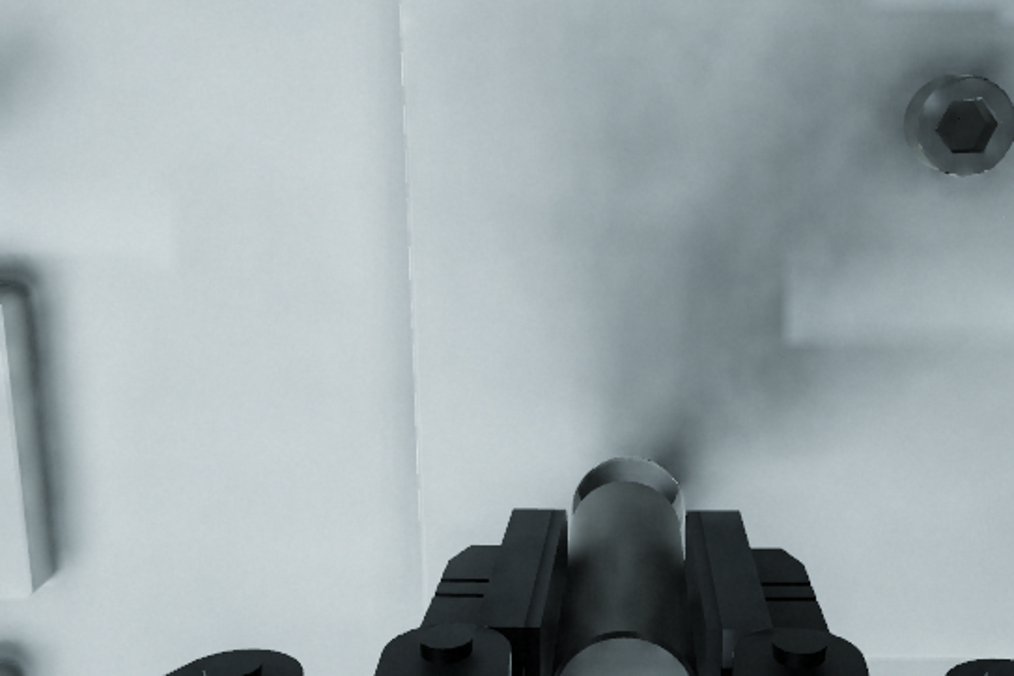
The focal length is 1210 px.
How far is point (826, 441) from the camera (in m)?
0.181
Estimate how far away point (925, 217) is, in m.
0.174
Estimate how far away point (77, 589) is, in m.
0.203
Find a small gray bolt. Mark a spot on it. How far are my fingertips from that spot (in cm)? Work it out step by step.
Where the fingertips would meet: at (625, 604), depth ≈ 15.0 cm
Small gray bolt: at (958, 139), depth ≈ 16.1 cm
Ahead = object depth - fingertip depth = 16.1 - 15.0 = 1.1 cm
Right of the fingertips ≈ 4.5 cm
Down from the fingertips ≈ -5.9 cm
Distance = √(ahead² + right² + down²) = √(1.1² + 4.5² + (-5.9)²) = 7.5 cm
